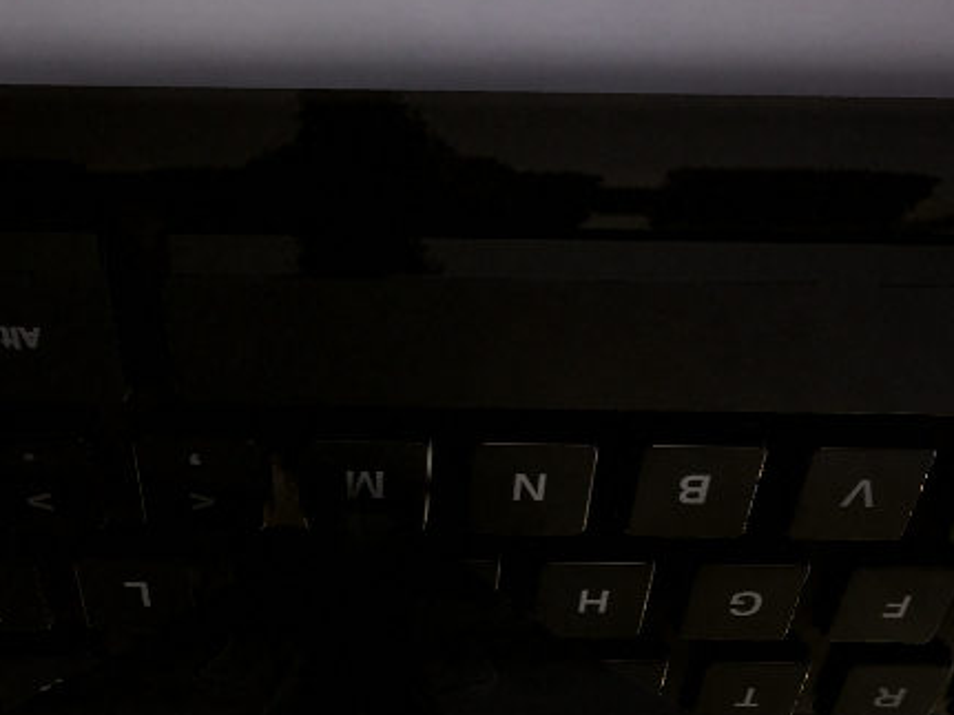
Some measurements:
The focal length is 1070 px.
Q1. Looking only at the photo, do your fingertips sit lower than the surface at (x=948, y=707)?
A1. no

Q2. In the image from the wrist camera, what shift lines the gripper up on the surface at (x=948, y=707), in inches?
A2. right by 3.2 inches; down by 1.5 inches

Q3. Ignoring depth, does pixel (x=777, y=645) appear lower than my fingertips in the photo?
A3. yes

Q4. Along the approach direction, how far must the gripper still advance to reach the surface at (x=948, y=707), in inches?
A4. approx. 0.5 inches

